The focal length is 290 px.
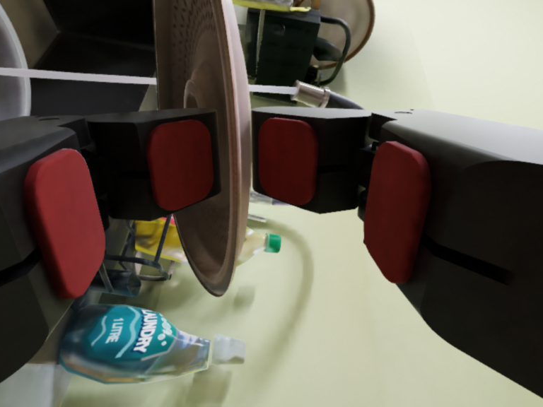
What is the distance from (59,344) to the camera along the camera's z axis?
1.286ft

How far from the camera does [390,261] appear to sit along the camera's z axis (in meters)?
0.077

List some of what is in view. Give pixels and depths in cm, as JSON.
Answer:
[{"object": "teal detergent bottle", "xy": [103, 342], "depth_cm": 39.8}]

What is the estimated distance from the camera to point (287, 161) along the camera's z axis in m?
0.120

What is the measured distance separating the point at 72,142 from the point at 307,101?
0.298m

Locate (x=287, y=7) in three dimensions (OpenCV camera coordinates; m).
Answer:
(0.032, -0.406, 0.612)

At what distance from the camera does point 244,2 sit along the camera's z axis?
59.3cm

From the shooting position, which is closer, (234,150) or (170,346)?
(234,150)

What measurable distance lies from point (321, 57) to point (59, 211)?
2.335ft

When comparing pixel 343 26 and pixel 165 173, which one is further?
pixel 343 26

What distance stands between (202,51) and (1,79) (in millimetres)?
373

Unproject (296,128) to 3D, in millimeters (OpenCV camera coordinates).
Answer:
(9, -28, 112)

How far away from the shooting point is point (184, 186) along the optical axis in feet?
0.388

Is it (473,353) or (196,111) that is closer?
(473,353)

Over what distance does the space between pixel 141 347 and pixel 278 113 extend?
416 mm

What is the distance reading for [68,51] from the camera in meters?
0.580

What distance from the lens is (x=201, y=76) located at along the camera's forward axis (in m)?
0.203

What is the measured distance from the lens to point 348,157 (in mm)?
115
